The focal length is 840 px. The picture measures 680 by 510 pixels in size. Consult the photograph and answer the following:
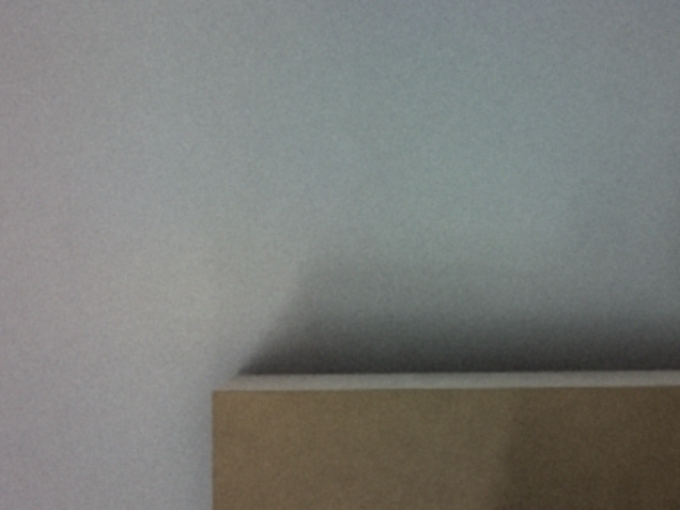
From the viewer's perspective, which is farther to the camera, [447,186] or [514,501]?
[447,186]

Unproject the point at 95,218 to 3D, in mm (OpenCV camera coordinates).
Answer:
(-64, -10, 223)

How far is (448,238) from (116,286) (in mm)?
88

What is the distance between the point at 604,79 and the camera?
226mm

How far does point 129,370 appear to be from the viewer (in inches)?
8.68

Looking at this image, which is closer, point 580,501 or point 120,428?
point 580,501

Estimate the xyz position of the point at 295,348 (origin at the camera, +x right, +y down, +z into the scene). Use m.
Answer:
(-0.012, 0.025, 0.221)

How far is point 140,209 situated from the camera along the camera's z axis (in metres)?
0.223

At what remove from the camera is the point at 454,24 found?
0.743 ft

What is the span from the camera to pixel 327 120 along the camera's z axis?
0.737 ft

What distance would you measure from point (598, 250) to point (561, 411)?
0.059 metres

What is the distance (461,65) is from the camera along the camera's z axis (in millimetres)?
226

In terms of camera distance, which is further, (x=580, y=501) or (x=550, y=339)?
(x=550, y=339)

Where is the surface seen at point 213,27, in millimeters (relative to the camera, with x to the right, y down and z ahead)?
(-34, -61, 226)

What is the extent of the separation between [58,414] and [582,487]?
132 millimetres

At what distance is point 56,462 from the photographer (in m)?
0.219

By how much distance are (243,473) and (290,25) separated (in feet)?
0.386

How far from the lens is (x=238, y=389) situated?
18.4cm

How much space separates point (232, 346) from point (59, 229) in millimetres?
55

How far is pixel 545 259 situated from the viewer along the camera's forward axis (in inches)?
8.78

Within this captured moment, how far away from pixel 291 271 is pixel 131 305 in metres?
0.043
